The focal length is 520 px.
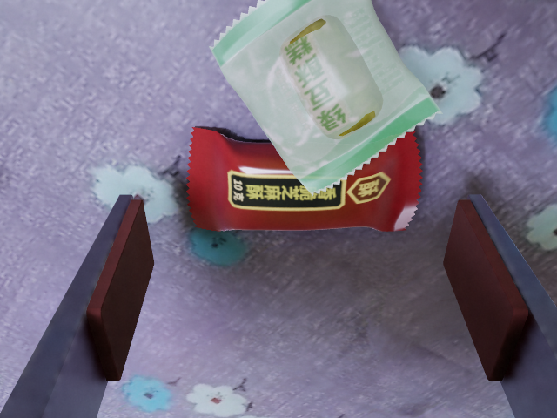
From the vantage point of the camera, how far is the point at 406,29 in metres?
0.139

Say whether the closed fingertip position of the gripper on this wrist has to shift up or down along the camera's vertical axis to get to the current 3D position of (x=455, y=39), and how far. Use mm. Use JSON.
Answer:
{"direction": "up", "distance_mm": 52}

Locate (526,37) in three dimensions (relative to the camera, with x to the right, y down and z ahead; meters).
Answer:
(0.066, -0.046, 0.139)

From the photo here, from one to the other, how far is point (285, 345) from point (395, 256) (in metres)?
0.062

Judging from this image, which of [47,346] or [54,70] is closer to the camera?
[47,346]

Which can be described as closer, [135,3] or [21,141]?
[135,3]

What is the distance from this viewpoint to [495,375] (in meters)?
0.119

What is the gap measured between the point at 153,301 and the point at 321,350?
71 mm

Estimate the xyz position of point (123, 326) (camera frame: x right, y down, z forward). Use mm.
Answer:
(-36, 27, 123)

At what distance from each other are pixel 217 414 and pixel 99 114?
15.3cm

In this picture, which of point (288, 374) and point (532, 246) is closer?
point (532, 246)

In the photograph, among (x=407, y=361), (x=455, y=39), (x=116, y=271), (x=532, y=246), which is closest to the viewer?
(x=116, y=271)

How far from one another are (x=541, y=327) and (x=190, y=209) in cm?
10.4

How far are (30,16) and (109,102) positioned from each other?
0.029m

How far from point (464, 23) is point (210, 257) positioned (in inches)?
4.32

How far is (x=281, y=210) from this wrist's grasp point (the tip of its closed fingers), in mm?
9

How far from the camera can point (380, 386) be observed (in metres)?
0.227

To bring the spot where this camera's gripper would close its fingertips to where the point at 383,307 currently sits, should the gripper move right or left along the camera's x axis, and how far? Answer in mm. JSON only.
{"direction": "right", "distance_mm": 34}

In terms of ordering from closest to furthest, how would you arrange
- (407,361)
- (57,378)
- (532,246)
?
1. (57,378)
2. (532,246)
3. (407,361)

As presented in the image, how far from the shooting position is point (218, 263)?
0.188 m

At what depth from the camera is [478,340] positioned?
0.127 meters

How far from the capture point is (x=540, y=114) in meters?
0.152

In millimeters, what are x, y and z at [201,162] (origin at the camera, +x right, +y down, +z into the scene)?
(-23, -14, 158)

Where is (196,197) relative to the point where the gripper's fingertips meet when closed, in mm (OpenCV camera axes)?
(-32, -10, 16)

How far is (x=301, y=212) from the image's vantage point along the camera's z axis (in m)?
0.153

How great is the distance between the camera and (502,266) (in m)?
0.118

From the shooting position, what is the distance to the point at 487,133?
0.156 meters
